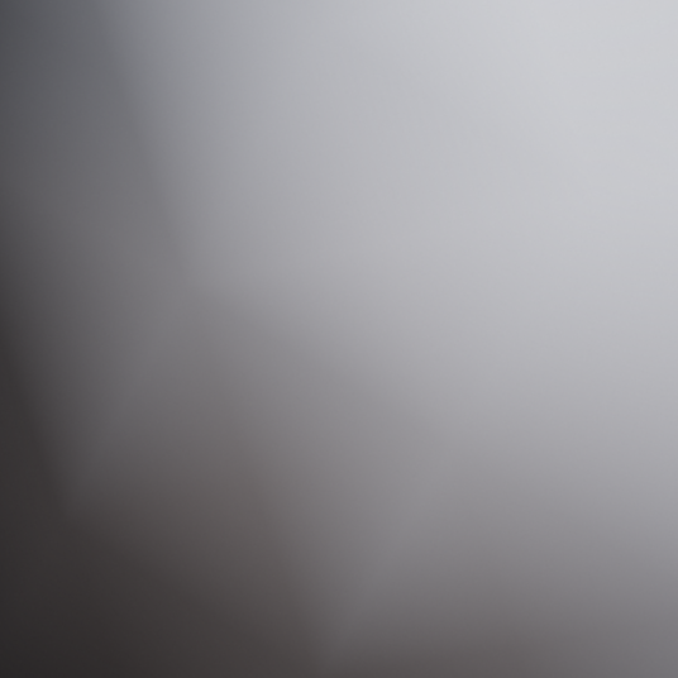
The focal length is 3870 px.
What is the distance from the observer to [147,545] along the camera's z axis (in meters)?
1.746

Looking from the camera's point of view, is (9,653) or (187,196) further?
(9,653)

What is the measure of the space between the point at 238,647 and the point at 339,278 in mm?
191

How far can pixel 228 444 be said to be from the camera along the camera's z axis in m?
1.714

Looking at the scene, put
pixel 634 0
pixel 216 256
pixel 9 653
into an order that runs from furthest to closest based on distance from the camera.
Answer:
1. pixel 9 653
2. pixel 216 256
3. pixel 634 0

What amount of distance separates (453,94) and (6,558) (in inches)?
12.75

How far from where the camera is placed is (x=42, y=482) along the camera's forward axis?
1.751m

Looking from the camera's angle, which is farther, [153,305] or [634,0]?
[153,305]

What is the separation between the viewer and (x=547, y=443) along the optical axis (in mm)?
1663

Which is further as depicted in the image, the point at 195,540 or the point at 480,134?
the point at 195,540

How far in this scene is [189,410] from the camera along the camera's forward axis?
5.622 feet

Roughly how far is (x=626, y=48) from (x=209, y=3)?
0.598 feet

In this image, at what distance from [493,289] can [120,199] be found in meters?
0.171

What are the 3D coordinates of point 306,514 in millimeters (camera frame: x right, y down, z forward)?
(-14, 78, 1714)

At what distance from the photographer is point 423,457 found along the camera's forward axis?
168.5 centimetres

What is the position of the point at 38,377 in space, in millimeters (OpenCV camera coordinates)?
(-135, 17, 1732)

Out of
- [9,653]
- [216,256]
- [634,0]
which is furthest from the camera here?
[9,653]

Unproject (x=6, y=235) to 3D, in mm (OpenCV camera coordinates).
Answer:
(-147, -46, 1711)

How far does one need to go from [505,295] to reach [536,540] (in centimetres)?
11.4

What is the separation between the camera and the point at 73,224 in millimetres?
1698

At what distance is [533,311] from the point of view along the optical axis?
1.643 meters

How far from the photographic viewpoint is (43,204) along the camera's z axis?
5.576 ft

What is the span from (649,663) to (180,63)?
33.1 centimetres
